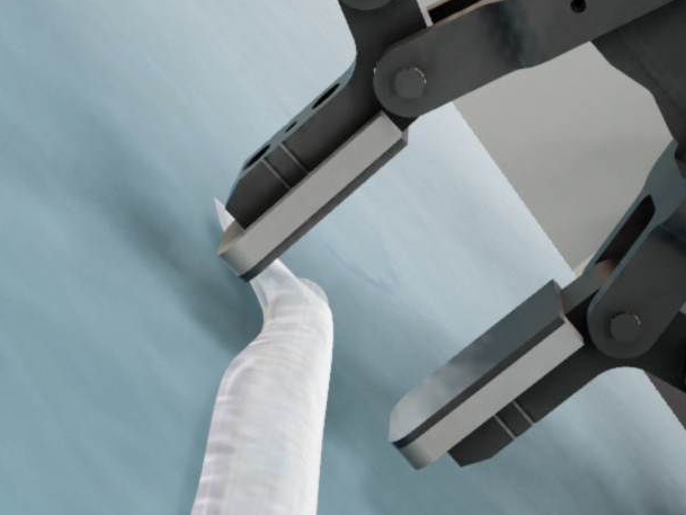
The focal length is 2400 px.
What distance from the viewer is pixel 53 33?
462 millimetres

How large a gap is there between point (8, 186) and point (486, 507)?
15.3cm

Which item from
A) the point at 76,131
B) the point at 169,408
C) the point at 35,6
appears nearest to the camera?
the point at 169,408

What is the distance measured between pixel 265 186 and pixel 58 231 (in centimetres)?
4.0

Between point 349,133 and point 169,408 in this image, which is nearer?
point 169,408

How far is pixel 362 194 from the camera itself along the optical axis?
60.6 centimetres

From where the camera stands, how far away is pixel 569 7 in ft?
1.252

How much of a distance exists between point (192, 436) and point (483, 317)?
0.887 feet

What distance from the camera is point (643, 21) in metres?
0.388

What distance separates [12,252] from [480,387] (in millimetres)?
91

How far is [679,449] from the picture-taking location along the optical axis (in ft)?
2.459

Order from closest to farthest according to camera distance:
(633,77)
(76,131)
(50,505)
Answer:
(50,505), (633,77), (76,131)

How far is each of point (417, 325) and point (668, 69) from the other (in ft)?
0.572

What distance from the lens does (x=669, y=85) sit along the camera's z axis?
39.1 centimetres

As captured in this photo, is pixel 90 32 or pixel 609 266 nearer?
pixel 609 266

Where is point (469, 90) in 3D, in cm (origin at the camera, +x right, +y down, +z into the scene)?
(2.1, -2.7, 39.1)

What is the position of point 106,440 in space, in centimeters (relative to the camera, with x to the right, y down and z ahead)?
(-3.3, 2.5, 33.4)

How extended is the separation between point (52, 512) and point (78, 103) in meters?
0.155

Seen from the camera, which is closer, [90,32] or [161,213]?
[161,213]

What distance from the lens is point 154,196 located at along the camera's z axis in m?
0.442

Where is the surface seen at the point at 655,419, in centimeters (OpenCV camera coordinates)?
(9.7, 5.1, 74.8)

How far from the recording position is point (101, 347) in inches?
14.13

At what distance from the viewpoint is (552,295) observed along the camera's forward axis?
16.33 inches
